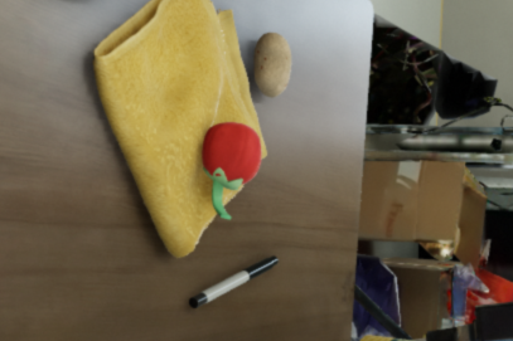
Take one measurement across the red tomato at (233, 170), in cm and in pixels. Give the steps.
True size ≈ 4.3 cm
Endpoints: (204, 170), (258, 170)
Size in the image = 258 − 204 = 54 px
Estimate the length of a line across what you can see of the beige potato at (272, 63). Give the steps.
True size ≈ 6.0 cm
Endpoints: (272, 33), (272, 98)
Size in the image = 98 − 33 = 65 px
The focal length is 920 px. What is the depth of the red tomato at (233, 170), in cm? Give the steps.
Distance from the camera = focal length × true size ÷ size in the image = 920 × 4.3 ÷ 54 = 73.3 cm
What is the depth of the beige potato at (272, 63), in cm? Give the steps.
Distance from the camera = focal length × true size ÷ size in the image = 920 × 6.0 ÷ 65 = 84.9 cm
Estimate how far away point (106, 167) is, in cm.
67.4
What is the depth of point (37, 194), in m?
0.61
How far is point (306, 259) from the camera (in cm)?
99.1
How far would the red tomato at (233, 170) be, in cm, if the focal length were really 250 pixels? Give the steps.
Distance from the camera = focal length × true size ÷ size in the image = 250 × 4.3 ÷ 54 = 19.9 cm
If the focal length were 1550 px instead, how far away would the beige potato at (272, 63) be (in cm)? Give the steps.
Distance from the camera = focal length × true size ÷ size in the image = 1550 × 6.0 ÷ 65 = 143.1 cm
